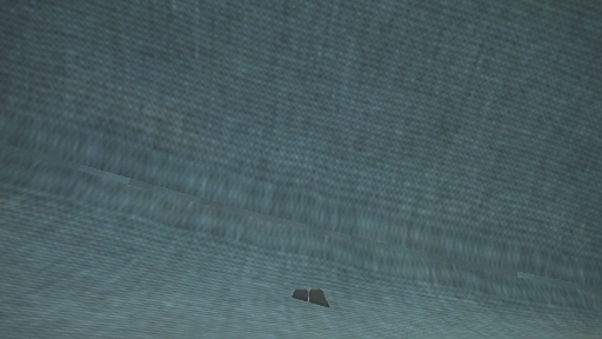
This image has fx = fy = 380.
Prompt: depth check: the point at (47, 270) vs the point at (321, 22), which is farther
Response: the point at (321, 22)

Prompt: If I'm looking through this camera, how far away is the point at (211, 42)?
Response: 0.131 meters

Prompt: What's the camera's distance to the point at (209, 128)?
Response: 0.144 meters

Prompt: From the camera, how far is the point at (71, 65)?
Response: 0.131 meters

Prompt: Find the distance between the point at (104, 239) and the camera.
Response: 0.115 meters

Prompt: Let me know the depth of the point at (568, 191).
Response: 0.155 meters

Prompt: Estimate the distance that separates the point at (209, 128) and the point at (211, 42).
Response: 0.031 meters

